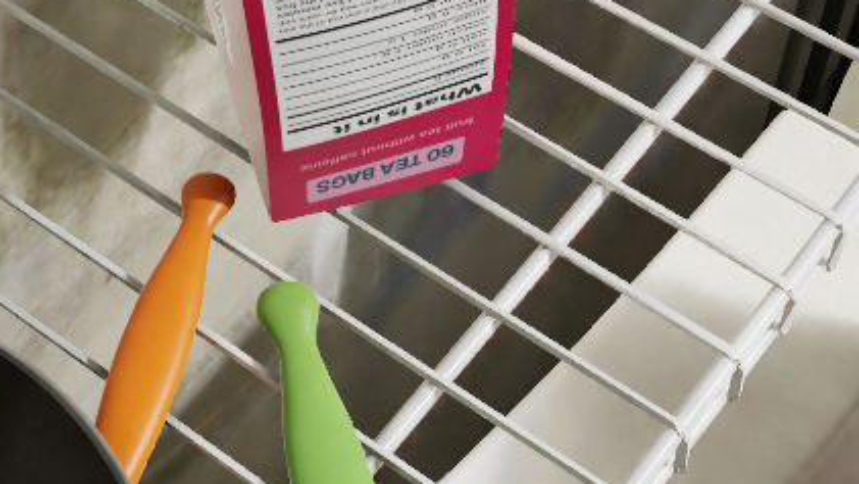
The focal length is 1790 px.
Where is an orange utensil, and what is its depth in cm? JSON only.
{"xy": [143, 391], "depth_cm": 45.7}
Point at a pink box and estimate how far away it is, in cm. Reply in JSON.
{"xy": [402, 50], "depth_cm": 43.3}
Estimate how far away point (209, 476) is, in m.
1.14
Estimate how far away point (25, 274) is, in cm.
81.8
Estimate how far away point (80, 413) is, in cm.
42.4
